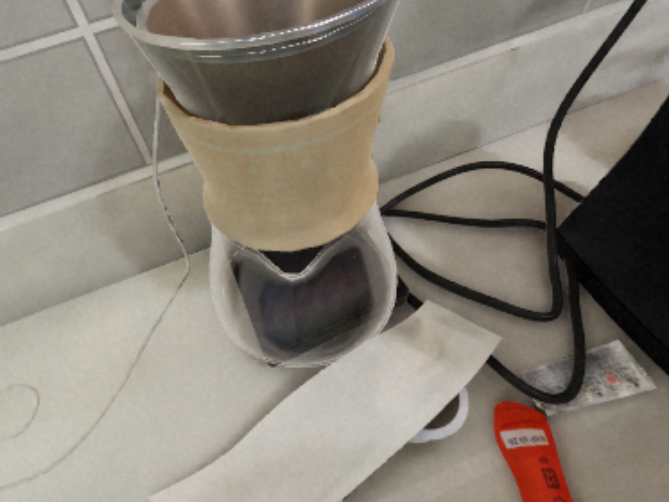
I'd like to know which is nearer the camera: the steel filter located at (264, 43) or the long red packet located at (538, 495).
steel filter

i need the depth for the small grey printed packet located at (612, 366)
Measure in m.
0.305

distance camera the tan cylinder located at (318, 192)
Measure in m.
0.175

Compared with the glass coffee maker located at (298, 318), is the black power cord located at (578, 375) farther from the camera? Reply YES or NO.
YES.

Give me the depth of the spot at (607, 332). Measure in m.
0.325

